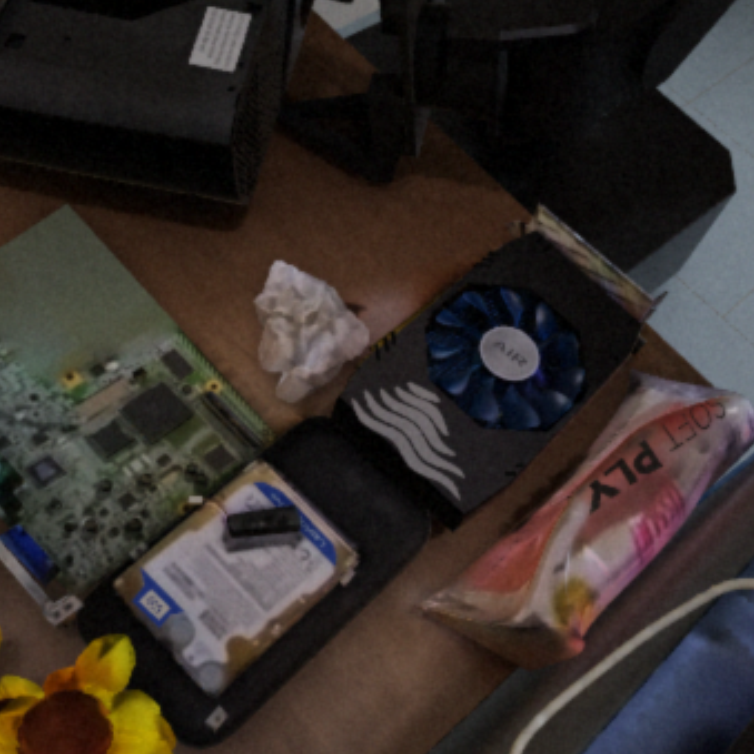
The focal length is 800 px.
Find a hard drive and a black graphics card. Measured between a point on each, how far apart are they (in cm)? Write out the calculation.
Hard drive: at (194, 603), depth ≈ 37.5 cm
Black graphics card: at (461, 445), depth ≈ 40.9 cm
Gap in the image plane ≈ 14.7 cm
Depth gap = 40.9 − 37.5 = 3.4 cm
Straight-line distance = √(gap in the image plane² + depth gap²) = √(14.7² + 3.4²) = 15.1 cm
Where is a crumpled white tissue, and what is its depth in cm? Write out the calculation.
Pixel: (310, 312)
Edge pixels: (258, 358), (335, 293)
Size in pixels = √((335 − 258)² + (358 − 293)²) = 101 px
Actual size ≈ 6.2 cm
Depth = focal length × actual size ÷ size in pixels = 800 × 6.2 ÷ 101 = 49.1 cm
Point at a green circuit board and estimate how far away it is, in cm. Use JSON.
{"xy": [47, 421], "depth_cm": 43.5}
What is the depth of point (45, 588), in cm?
40.5
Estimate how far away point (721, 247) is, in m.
1.596
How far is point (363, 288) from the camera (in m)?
0.511
